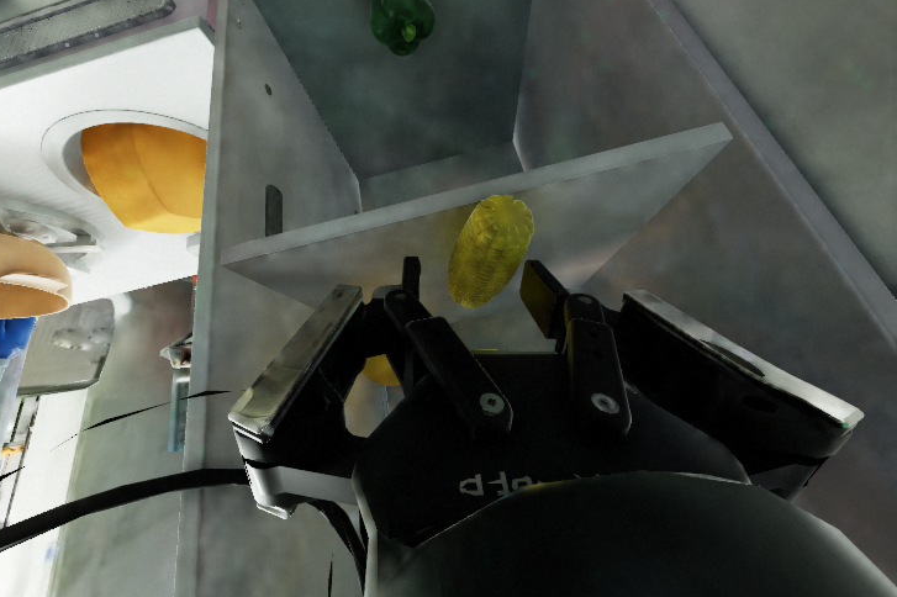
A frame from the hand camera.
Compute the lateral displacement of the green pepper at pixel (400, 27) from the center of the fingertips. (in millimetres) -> left by 37
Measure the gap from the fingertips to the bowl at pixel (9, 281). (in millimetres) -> 388
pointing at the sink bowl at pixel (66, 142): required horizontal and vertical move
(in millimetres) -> left by 300 and up by 53
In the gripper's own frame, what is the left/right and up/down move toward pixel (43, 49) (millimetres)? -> left by 279 and up by 113
